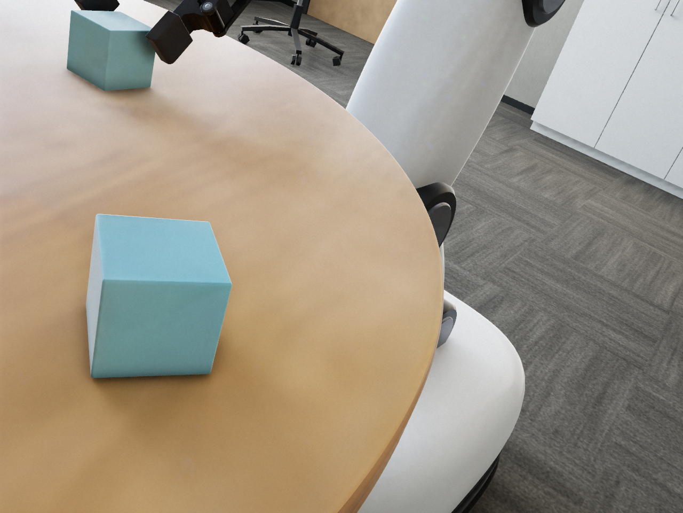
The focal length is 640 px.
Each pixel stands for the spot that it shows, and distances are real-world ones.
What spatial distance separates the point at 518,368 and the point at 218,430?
41.15 inches

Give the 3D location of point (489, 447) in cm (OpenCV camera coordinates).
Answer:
(23.1, 29.8, 99.7)

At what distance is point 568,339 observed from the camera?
71.29 inches

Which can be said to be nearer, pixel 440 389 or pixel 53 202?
pixel 53 202

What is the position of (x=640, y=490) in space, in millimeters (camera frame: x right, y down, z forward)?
(634, 496, 1354)

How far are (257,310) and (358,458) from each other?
0.06m

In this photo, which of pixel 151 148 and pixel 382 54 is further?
pixel 382 54

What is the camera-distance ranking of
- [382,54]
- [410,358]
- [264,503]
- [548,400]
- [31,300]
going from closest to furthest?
[264,503], [31,300], [410,358], [382,54], [548,400]

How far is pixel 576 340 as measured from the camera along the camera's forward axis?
1.82 metres

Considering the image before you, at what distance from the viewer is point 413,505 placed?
0.85 metres

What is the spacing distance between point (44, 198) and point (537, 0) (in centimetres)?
63.2

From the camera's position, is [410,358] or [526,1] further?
[526,1]

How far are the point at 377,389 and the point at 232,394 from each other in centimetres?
4.3

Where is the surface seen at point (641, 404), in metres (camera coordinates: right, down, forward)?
(0.768, 0.379, 1.634)

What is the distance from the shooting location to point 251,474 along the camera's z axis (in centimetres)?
14.7

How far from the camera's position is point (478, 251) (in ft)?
7.01

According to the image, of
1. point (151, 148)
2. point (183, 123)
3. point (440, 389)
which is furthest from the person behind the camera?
point (440, 389)

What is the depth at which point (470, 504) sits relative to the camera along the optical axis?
109.5cm

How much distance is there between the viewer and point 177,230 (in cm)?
17.0

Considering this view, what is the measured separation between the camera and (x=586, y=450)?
141.6cm

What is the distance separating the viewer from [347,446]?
0.16 m

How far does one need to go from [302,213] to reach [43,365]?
0.13 metres

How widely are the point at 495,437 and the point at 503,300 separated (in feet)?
3.06
